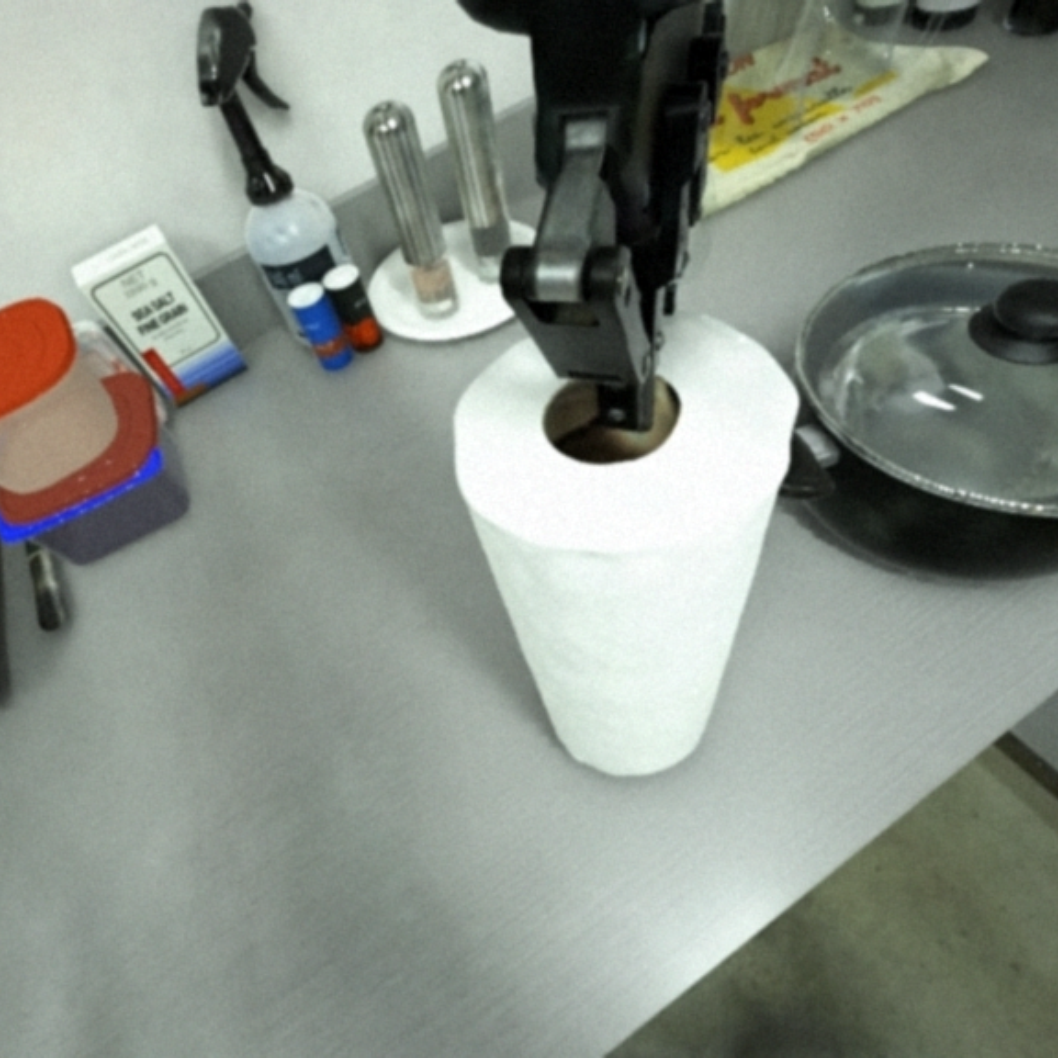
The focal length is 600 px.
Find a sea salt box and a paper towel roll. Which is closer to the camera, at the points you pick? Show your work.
Sea salt box: at (197, 359), depth ≈ 70.4 cm
Paper towel roll: at (594, 592), depth ≈ 18.5 cm
Compare the depths: 18.5 < 70.4
Answer: paper towel roll
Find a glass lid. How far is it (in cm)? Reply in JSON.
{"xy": [937, 346], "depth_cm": 39.1}
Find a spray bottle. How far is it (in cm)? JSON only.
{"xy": [309, 248], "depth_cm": 63.6}
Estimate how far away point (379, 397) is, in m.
0.669
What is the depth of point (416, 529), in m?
0.560
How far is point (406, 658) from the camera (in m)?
0.492
